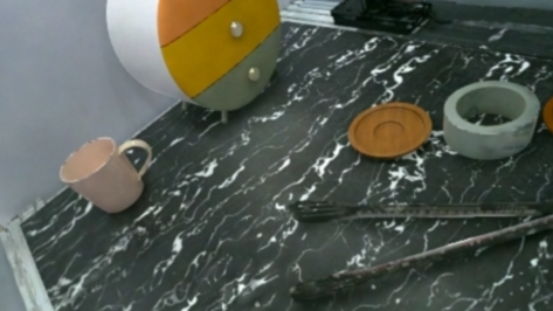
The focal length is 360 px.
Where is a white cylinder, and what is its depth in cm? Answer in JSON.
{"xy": [193, 13], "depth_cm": 49.3}
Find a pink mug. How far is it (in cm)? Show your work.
Location: (113, 189)
Edge pixels: (81, 146), (142, 190)
Size in pixels = √((142 − 81)² + (190 − 146)²) = 75 px
True size ≈ 11.6 cm
Distance from the camera = focal length × true size ÷ size in pixels = 360 × 11.6 ÷ 75 = 55.7 cm
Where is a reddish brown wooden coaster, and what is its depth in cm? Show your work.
Location: (394, 121)
Edge pixels: (348, 130), (431, 130)
Size in pixels = 431 − 348 = 83 px
True size ≈ 10.9 cm
Distance from the camera = focal length × true size ÷ size in pixels = 360 × 10.9 ÷ 83 = 47.3 cm
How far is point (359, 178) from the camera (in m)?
0.46
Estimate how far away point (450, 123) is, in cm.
42.1
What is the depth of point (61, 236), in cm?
57.9
